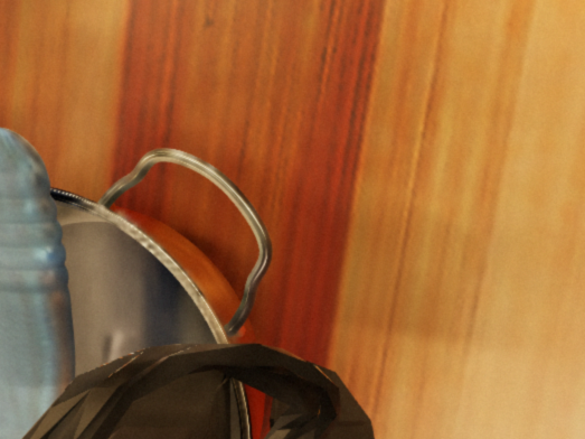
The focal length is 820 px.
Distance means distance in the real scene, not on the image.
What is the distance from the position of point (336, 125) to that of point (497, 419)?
0.233ft

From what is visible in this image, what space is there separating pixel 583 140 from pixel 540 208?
16mm

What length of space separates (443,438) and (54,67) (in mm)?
124

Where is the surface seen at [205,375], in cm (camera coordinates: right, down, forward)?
(-1.7, 3.1, 16.4)

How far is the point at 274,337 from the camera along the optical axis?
0.612 ft

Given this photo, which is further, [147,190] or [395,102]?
[147,190]

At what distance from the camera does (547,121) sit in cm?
16.2

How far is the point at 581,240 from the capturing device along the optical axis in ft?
0.532

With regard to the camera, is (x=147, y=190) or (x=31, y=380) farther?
(x=147, y=190)

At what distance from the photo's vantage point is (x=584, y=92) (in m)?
0.159

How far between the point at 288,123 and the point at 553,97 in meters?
0.056

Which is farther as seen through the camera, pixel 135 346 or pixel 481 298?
pixel 135 346

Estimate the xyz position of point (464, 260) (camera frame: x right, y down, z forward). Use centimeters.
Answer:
(3.6, 0.9, 17.0)

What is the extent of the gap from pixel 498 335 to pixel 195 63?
0.089 meters

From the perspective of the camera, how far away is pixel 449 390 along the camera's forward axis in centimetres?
17.5

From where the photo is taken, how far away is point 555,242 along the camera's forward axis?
164 millimetres

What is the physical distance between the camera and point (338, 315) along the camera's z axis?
0.181 meters

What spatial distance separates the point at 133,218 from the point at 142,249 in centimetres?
1.7

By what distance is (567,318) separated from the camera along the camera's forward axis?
0.165 m

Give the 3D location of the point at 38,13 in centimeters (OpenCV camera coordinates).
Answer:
(-6.0, -4.9, 19.6)

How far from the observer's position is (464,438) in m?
0.175
